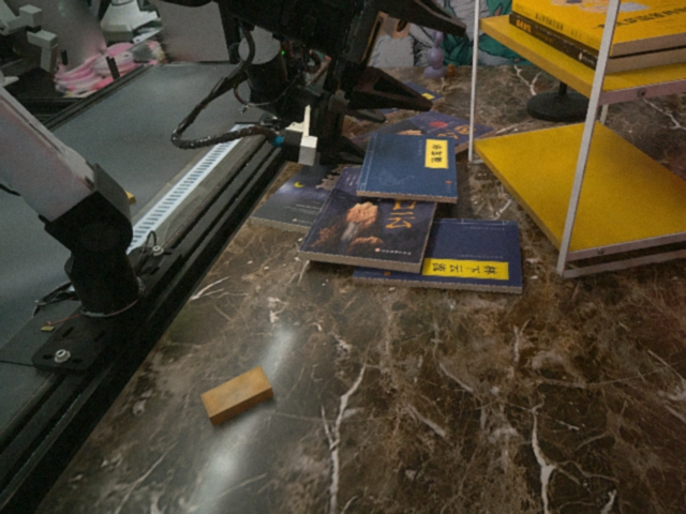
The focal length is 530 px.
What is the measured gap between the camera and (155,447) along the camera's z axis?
0.453 m

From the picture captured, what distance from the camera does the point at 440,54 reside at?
1.101m

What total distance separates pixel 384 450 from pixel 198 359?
0.698 ft

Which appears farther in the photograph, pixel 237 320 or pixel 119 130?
pixel 119 130

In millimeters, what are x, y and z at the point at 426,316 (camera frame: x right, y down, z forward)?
(86, 62, 548)

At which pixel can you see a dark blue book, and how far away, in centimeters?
[449, 242], 63.3 centimeters

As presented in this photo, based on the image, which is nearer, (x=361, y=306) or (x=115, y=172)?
(x=361, y=306)

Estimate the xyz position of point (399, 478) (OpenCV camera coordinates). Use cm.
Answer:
(4.3, 17.1, 40.8)

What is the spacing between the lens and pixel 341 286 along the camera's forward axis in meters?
0.601

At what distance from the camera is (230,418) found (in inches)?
18.47

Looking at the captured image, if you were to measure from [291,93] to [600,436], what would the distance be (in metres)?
0.584

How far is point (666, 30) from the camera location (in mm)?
478

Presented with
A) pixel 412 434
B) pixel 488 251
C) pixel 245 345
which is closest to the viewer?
pixel 412 434

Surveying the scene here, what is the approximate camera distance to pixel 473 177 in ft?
2.529

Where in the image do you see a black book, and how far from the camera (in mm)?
(563, 44), 531 mm

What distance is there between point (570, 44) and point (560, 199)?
18.4 cm

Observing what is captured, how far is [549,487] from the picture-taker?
1.279ft

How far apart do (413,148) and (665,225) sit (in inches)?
13.77

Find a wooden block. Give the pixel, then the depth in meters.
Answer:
(229,393), 0.475 meters

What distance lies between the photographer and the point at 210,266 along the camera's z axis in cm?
69.6
